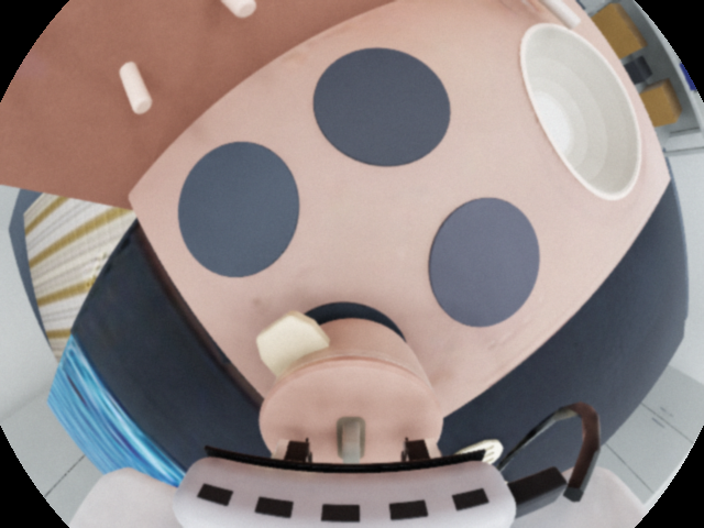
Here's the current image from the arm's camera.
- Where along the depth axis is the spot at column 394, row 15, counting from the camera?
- Approximately 15.3 centimetres.
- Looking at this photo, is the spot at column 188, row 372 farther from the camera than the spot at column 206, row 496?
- yes
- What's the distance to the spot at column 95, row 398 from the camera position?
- That's 25.8 centimetres.
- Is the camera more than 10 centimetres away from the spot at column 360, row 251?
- yes
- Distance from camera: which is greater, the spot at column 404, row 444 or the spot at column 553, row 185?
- The spot at column 553, row 185 lies farther out.
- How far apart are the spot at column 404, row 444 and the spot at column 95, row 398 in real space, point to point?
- The distance is about 50.6 centimetres.
